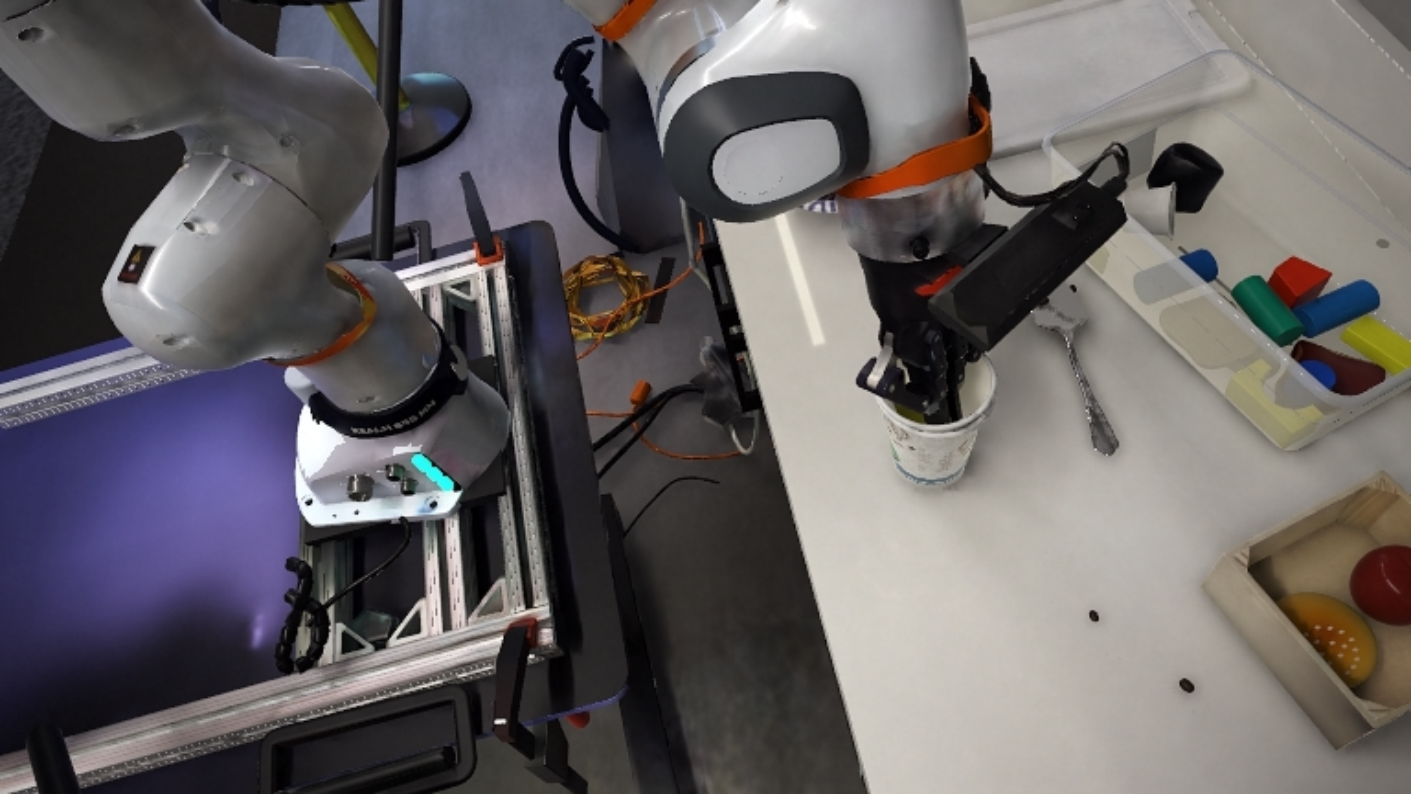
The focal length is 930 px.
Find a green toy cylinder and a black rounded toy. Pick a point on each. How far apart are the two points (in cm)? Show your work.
Green toy cylinder: pixel (1263, 302), depth ~ 77.7 cm
Black rounded toy: pixel (1204, 171), depth ~ 83.3 cm
Difference in the image plane ~ 12.5 cm
Depth difference = 83.3 - 77.7 = 5.6 cm
Straight-line distance = sqrt(difference in the image plane**2 + depth difference**2) = sqrt(12.5**2 + 5.6**2) = 13.7 cm
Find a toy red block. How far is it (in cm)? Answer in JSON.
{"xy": [1301, 283], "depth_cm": 77.1}
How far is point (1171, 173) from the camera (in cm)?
84.7
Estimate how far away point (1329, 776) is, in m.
0.611
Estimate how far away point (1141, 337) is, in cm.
81.5
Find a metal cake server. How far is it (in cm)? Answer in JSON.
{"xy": [1062, 306], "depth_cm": 83.2}
